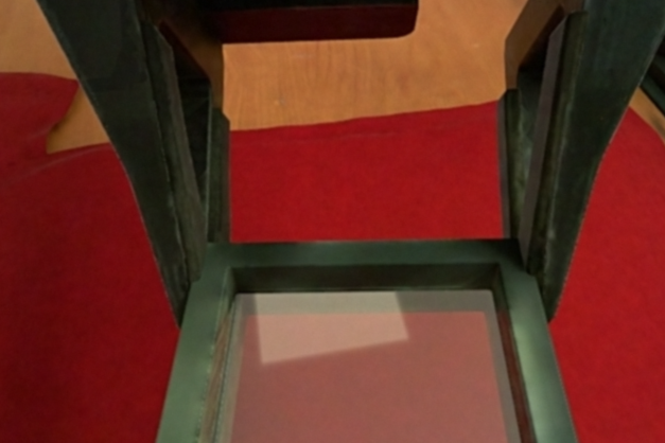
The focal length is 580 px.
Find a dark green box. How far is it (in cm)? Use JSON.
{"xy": [395, 360], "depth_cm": 11.4}
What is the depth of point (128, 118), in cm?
10.3
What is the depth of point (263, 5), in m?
0.14
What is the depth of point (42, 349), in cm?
27.7
